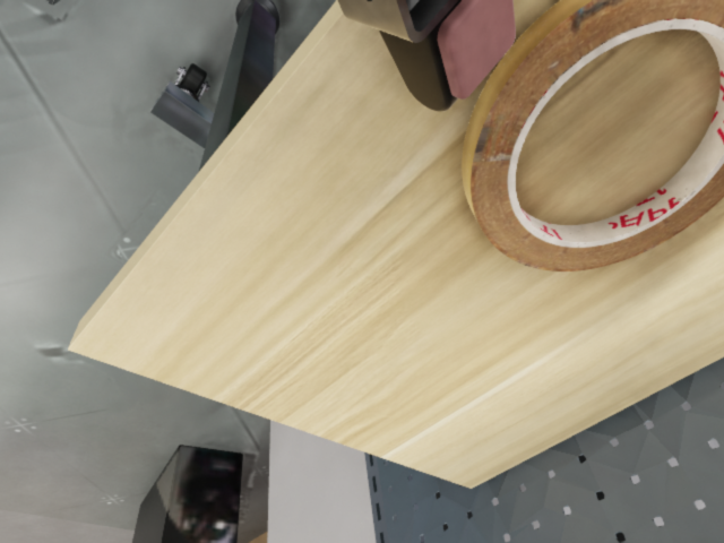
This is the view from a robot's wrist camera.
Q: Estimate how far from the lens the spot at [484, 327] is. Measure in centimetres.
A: 22.7 cm.
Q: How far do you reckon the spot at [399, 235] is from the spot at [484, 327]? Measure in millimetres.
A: 76 mm.
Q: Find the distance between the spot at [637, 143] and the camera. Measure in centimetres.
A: 16.6 cm.
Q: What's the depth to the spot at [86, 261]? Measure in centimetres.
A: 93.4 cm.
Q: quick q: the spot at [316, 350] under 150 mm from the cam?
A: No.
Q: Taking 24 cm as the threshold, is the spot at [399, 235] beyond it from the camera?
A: No.
